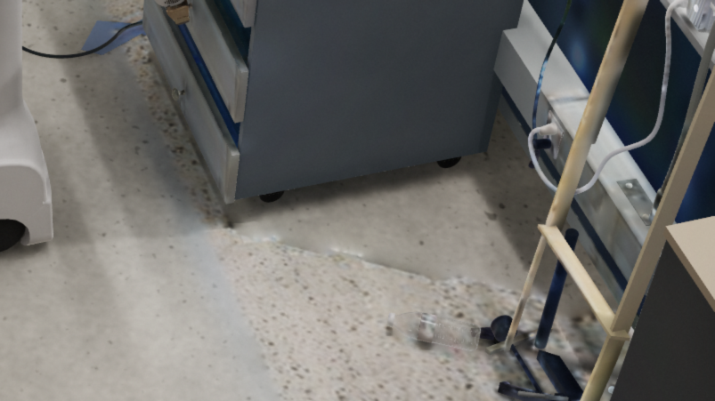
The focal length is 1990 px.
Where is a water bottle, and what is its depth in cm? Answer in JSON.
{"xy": [420, 327], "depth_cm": 412.4}
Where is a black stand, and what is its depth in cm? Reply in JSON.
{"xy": [568, 390], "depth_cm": 406.8}
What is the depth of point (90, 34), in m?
4.732
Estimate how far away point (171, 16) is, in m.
4.137
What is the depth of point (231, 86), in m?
4.072
